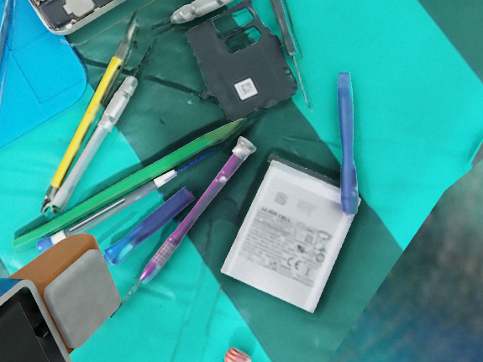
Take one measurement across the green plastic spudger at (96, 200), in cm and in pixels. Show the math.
Physical size ≈ 14.3 cm
Edge pixels: (12, 246), (245, 120)
Size in the image = √((245 − 12)² + (246 − 120)²) = 265 px
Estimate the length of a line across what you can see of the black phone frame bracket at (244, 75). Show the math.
Physical size ≈ 6.2 cm
Edge pixels: (212, 17), (262, 109)
Size in the image = √((262 − 212)² + (109 − 17)²) = 105 px
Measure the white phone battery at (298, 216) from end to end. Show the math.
Physical size ≈ 7.0 cm
Edge pixels: (266, 293), (317, 173)
Size in the image = √((317 − 266)² + (293 − 173)²) = 130 px
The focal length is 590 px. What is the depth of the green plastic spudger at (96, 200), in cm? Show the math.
Distance = focal length × physical size / size in the image = 590 × 14.3 / 265 = 31.8 cm
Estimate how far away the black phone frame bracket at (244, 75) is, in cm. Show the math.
Distance = focal length × physical size / size in the image = 590 × 6.2 / 105 = 34.8 cm
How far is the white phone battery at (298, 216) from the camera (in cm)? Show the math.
Distance = focal length × physical size / size in the image = 590 × 7.0 / 130 = 31.8 cm
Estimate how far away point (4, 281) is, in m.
0.166
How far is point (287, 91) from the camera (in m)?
0.330
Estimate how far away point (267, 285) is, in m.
0.309
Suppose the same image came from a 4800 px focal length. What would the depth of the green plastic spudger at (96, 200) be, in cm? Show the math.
Distance = focal length × physical size / size in the image = 4800 × 14.3 / 265 = 259.0 cm
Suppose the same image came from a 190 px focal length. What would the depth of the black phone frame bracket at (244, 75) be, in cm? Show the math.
Distance = focal length × physical size / size in the image = 190 × 6.2 / 105 = 11.2 cm
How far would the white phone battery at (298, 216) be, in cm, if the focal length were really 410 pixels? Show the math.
Distance = focal length × physical size / size in the image = 410 × 7.0 / 130 = 22.1 cm
